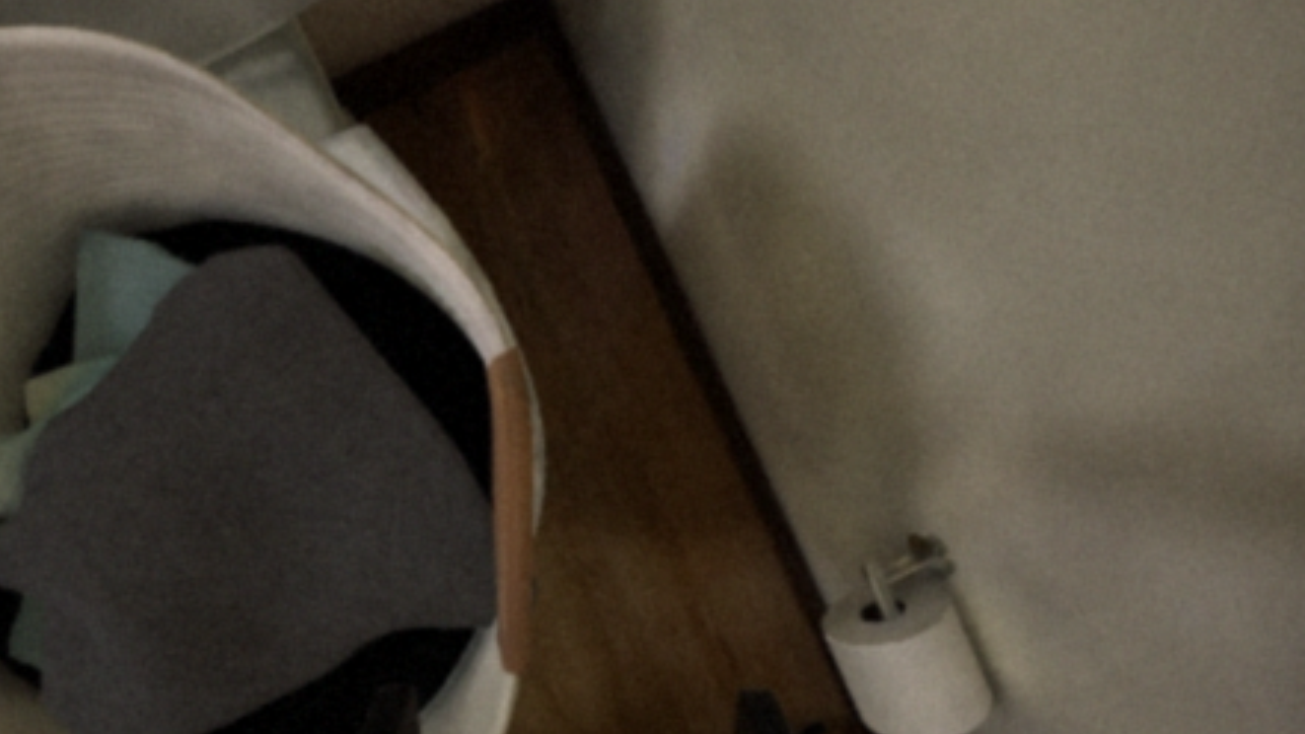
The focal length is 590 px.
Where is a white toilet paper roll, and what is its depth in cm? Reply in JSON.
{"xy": [880, 667], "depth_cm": 53.1}
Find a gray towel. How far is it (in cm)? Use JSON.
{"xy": [211, 593], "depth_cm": 28.6}
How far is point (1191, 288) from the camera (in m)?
0.259
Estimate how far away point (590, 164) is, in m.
1.015
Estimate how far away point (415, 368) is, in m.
0.400
